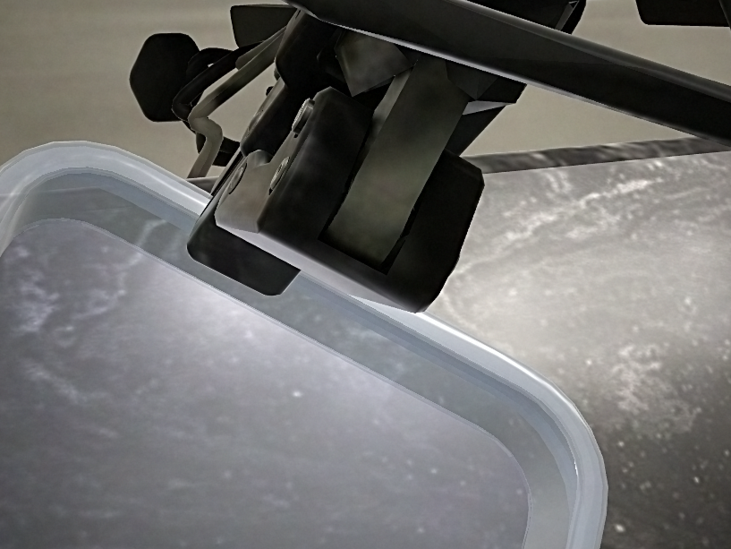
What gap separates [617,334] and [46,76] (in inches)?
47.08

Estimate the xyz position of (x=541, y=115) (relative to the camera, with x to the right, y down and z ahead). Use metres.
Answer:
(0.197, -0.178, 1.803)

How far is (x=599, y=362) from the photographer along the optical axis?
0.430 metres

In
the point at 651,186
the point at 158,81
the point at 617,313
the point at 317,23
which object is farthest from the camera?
the point at 158,81

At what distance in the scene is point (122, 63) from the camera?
5.253 feet

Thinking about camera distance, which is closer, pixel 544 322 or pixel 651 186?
pixel 544 322

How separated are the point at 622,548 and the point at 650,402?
1.85 inches

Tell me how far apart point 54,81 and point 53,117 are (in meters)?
0.045

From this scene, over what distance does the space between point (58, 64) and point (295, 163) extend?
139.2 centimetres

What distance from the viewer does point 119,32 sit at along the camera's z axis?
1.622m

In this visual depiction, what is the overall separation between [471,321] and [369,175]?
0.202 meters

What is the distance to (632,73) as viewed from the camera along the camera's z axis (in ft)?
0.400

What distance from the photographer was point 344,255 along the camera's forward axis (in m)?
0.220

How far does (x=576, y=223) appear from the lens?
455 mm

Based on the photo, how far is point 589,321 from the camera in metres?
0.436

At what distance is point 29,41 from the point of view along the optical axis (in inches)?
61.80

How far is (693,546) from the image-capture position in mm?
408

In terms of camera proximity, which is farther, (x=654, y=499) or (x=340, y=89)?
(x=654, y=499)

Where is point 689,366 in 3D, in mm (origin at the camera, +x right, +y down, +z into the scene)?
(89, 25, 442)

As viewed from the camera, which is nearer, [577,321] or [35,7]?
[577,321]

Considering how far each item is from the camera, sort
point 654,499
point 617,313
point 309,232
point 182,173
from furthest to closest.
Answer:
point 182,173 > point 617,313 > point 654,499 > point 309,232

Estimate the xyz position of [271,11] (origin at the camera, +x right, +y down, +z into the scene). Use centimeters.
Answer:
(-4.6, -12.9, 79.2)
